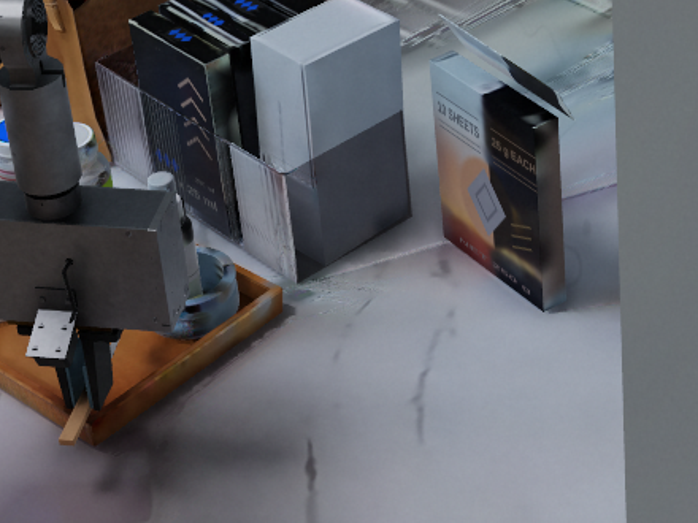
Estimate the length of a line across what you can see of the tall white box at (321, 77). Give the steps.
Real size ≈ 12.3 cm
Edge pixels: (257, 110), (399, 39)
Size in pixels = √((399 − 257)² + (110 − 39)²) = 159 px
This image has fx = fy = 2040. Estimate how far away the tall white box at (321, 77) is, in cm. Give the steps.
Distance = focal length × real size ÷ size in pixels = 2040 × 12.3 ÷ 159 = 157.8 cm
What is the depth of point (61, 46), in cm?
170.4
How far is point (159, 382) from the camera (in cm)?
145.3
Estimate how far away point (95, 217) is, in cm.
130.3
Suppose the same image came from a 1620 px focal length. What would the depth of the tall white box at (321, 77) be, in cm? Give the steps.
Distance = focal length × real size ÷ size in pixels = 1620 × 12.3 ÷ 159 = 125.3 cm
